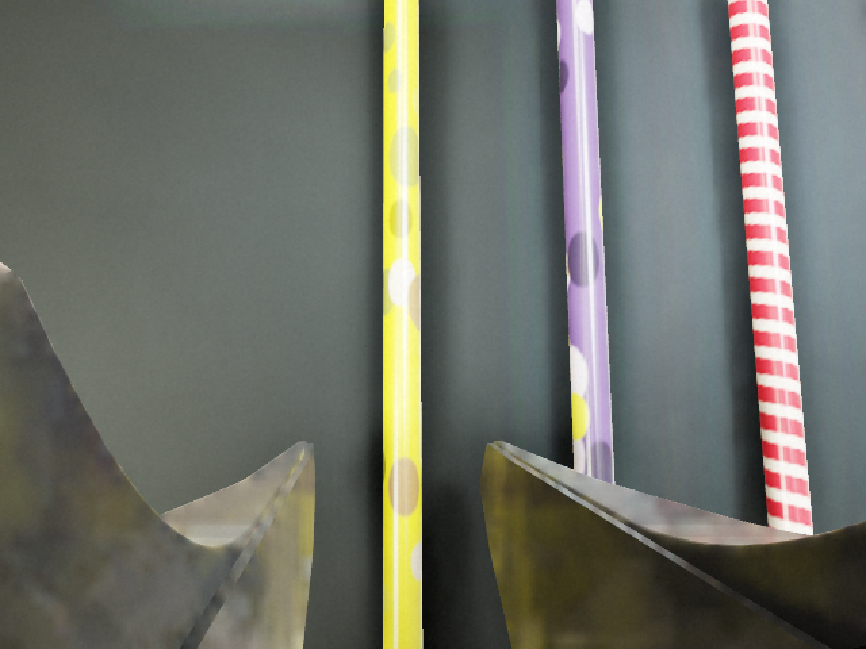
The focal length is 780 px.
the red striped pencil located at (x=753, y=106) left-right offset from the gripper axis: 70 millimeters to the right
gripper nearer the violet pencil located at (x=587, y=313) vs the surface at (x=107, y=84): the violet pencil located at (x=587, y=313)
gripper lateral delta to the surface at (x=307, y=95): 17 millimeters to the left
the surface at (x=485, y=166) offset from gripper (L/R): 20 millimeters to the right
